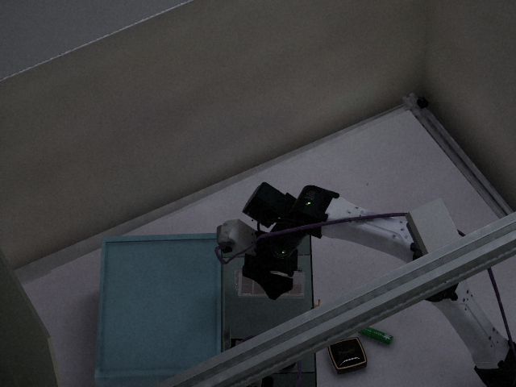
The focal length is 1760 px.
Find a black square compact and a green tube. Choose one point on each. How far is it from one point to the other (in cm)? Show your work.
Black square compact: pixel (349, 359), depth ≈ 340.1 cm
Green tube: pixel (378, 337), depth ≈ 343.9 cm
Gap across the image ≈ 7.1 cm
Depth gap = 343.9 - 340.1 = 3.8 cm
Total distance = √(gap across the image² + depth gap²) = √(7.1² + 3.8²) = 8.1 cm
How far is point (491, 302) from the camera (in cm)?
350.1
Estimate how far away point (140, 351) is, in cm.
326.7
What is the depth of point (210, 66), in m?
3.463
